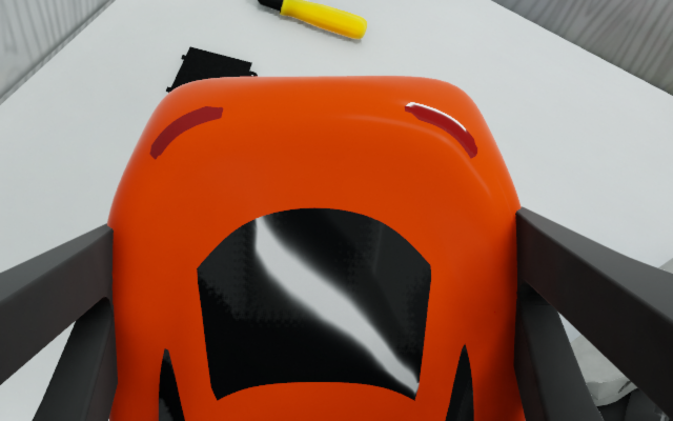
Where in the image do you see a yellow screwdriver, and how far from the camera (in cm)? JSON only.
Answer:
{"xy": [310, 9], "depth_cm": 53.1}

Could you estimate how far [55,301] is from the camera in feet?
0.296

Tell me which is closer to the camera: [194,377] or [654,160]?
[194,377]

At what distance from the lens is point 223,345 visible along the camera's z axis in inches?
4.23

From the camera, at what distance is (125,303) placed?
110mm

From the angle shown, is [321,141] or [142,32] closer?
[321,141]

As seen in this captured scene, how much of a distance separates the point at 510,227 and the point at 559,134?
1.622 ft

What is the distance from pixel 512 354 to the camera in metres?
0.113

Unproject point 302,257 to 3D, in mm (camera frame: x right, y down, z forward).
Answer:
(-6, 8, 108)

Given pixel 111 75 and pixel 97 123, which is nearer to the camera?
pixel 97 123

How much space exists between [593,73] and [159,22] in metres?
0.416

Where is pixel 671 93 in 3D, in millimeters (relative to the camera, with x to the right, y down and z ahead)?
(377, -132, 741)

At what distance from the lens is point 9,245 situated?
1.156ft

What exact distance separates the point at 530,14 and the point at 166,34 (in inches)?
17.01

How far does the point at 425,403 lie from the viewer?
107mm

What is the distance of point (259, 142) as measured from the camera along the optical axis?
109 millimetres

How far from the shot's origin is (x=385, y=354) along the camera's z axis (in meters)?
0.107

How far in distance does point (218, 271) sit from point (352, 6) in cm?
50.9
